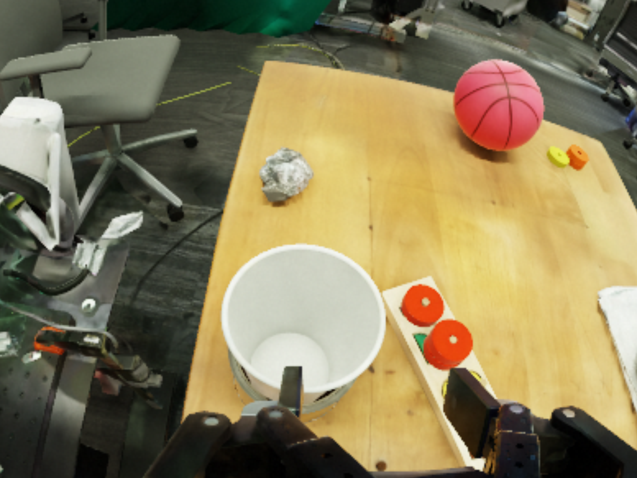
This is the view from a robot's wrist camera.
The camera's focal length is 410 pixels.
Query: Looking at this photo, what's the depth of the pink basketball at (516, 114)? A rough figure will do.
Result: About 17 inches.
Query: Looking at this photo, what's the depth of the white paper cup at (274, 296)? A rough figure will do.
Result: About 11 inches.
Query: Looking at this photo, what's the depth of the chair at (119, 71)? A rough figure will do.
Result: About 43 inches.
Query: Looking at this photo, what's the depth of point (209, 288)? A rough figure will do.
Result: About 13 inches.
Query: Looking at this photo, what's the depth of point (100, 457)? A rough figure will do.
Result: About 31 inches.
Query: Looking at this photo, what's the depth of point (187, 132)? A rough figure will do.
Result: About 62 inches.
